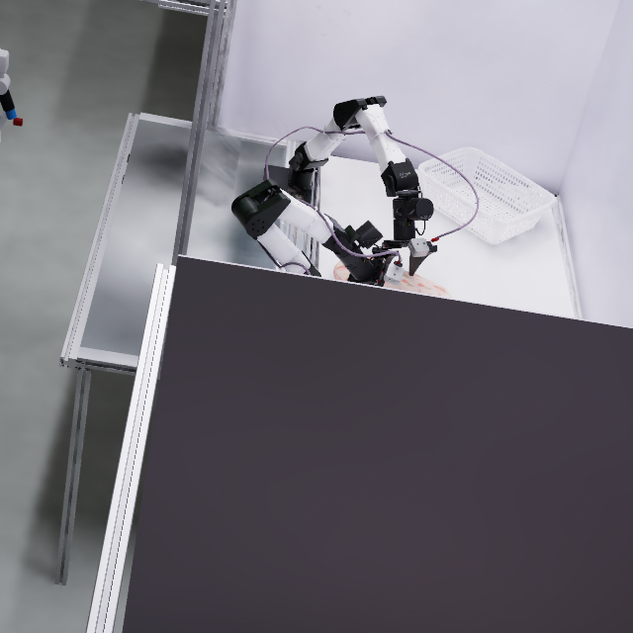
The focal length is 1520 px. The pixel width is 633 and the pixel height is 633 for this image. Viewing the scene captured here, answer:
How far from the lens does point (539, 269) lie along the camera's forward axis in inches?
166.76

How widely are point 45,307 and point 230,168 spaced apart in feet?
3.123

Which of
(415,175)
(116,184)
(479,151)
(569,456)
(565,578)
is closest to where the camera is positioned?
(569,456)

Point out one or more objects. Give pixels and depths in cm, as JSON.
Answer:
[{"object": "white plastic basket", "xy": [468, 162], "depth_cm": 451.9}]

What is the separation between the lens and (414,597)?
273.7 centimetres

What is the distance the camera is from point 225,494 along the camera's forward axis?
260.0 centimetres

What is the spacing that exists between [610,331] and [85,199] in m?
3.423

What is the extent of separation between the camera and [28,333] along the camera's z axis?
4.828 metres

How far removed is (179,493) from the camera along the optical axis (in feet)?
8.533

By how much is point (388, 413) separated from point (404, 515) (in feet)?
0.750

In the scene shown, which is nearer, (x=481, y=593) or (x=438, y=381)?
(x=438, y=381)

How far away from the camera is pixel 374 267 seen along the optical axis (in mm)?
3827

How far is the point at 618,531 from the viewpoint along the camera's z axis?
2631 mm

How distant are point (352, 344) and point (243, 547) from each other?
0.485 meters

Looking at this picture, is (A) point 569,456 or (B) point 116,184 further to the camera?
(B) point 116,184

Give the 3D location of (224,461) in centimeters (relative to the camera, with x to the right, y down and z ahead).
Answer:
(-15.6, 24.4, 255.7)

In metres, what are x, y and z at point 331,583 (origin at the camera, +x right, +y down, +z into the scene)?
(0.027, 0.477, 2.719)

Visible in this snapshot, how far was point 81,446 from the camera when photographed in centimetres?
371.9
